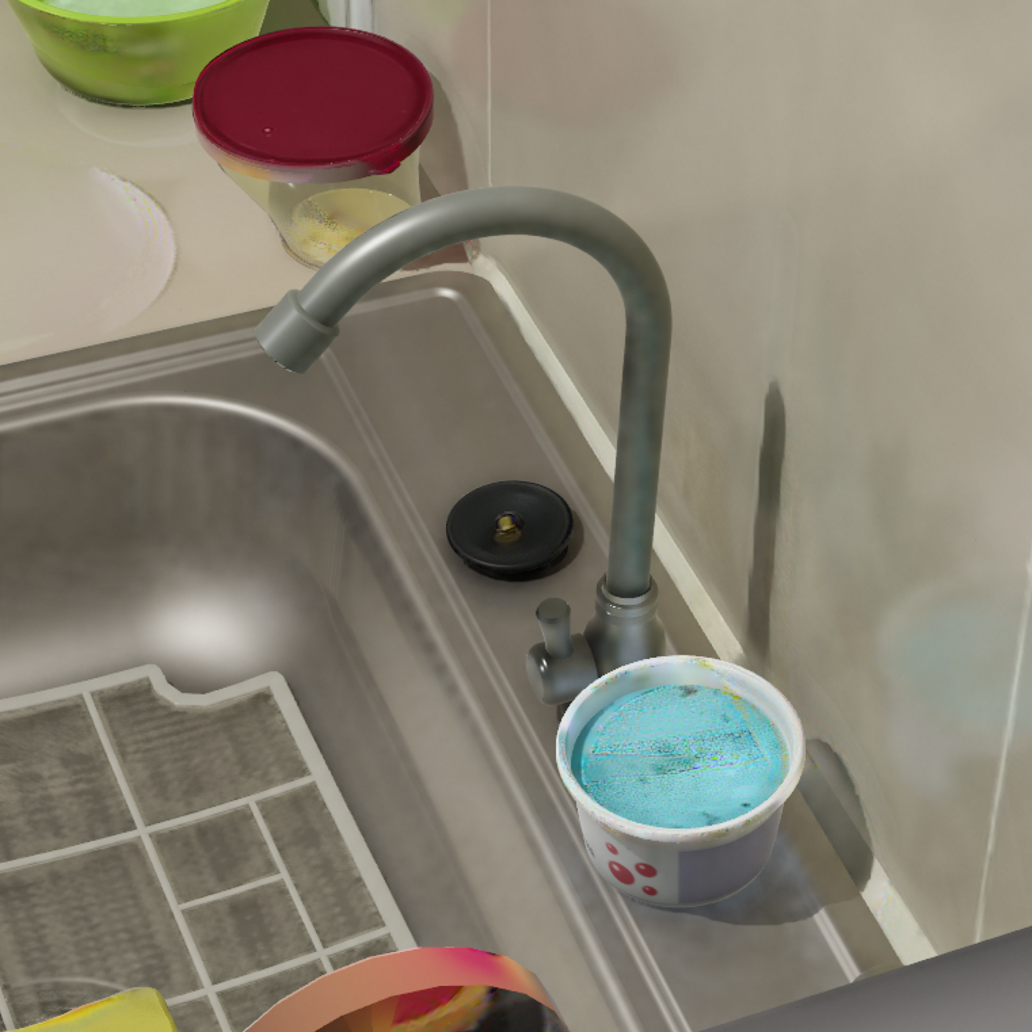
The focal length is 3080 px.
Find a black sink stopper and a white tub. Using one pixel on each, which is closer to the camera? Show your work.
Black sink stopper: at (511, 513), depth ≈ 138.2 cm
White tub: at (676, 777), depth ≈ 122.7 cm
Comparison: 122.7 < 138.2
Closer to the camera: white tub
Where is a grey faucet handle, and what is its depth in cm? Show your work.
Pixel: (555, 673)
Opposite edges: (526, 661), (585, 641)
Apparent size = √((585 − 526)² + (661 − 641)²) = 62 px
Actual size ≈ 2.6 cm
Depth = focal length × actual size / apparent size = 3080 × 2.6 / 62 = 129.2 cm
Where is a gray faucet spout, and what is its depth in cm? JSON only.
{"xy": [336, 289], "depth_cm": 110.0}
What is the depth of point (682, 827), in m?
1.21
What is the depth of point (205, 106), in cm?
150.2
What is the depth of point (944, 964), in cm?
56.7
